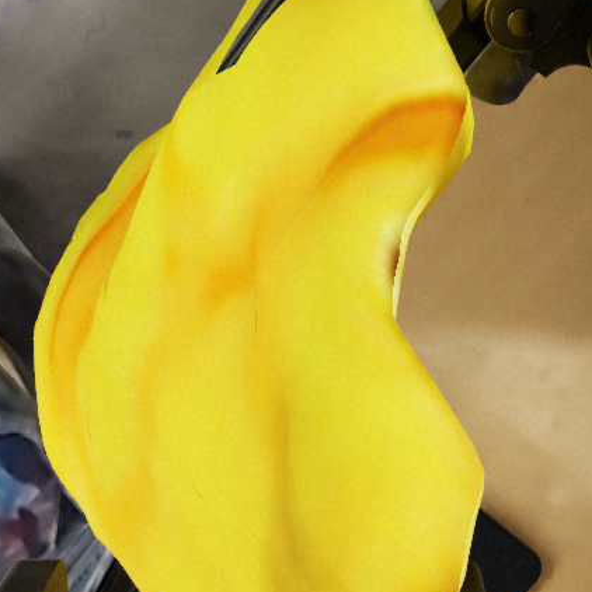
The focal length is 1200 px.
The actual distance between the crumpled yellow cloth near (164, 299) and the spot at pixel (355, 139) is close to 2.4in.
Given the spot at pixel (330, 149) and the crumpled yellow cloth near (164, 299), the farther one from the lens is the crumpled yellow cloth near (164, 299).
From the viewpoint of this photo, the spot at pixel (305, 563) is 6.0in away.
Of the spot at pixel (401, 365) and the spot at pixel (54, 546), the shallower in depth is the spot at pixel (401, 365).
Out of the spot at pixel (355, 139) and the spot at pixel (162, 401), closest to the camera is the spot at pixel (355, 139).
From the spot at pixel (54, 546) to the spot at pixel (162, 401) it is 21.4in.
